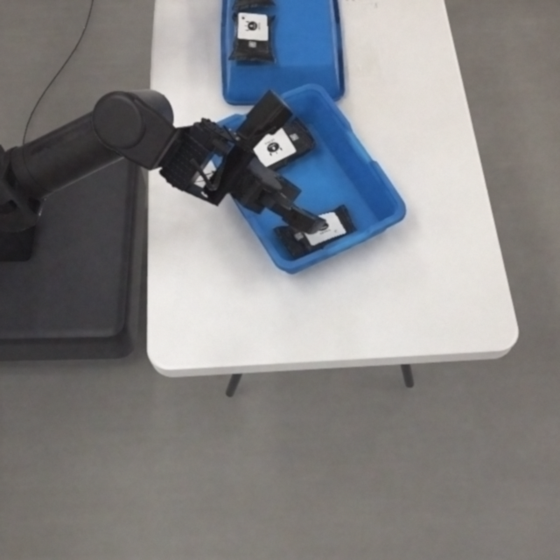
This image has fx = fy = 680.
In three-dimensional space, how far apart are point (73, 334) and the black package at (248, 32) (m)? About 0.85 m
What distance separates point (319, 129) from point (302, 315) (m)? About 0.37 m
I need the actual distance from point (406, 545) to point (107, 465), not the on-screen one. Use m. About 0.78 m
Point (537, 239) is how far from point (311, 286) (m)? About 1.14 m
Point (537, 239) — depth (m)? About 2.01 m
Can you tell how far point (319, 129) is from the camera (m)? About 1.26 m
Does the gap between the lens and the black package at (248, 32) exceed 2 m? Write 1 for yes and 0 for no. 0
